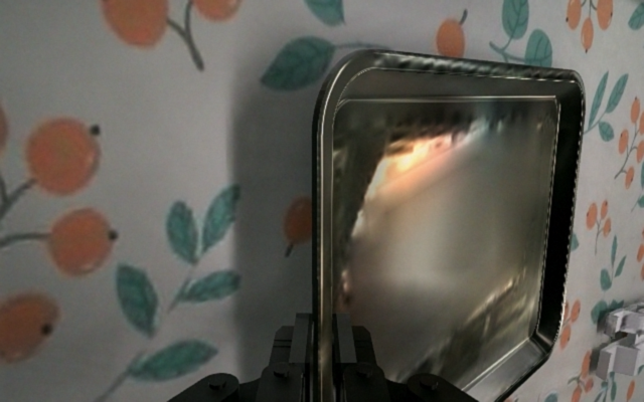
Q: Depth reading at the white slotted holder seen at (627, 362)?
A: About 0.479 meters.
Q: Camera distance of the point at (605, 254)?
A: About 0.452 meters.
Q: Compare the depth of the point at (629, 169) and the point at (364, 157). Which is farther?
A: The point at (629, 169).
